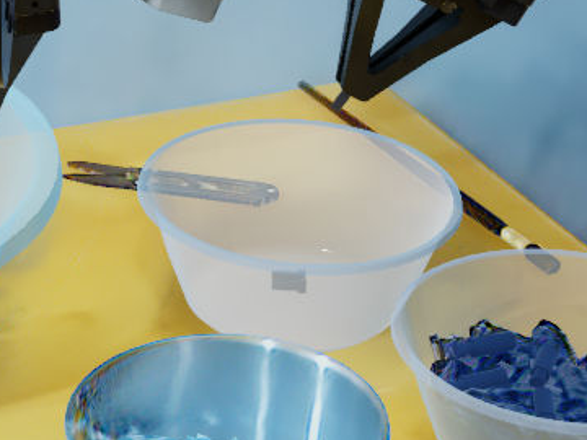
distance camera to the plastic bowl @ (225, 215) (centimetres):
120.3
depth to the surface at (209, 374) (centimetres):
103.0
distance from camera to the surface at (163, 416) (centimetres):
103.1
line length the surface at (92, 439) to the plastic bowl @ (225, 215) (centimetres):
22.5
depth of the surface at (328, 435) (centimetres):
102.2
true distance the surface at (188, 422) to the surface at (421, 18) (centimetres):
22.7
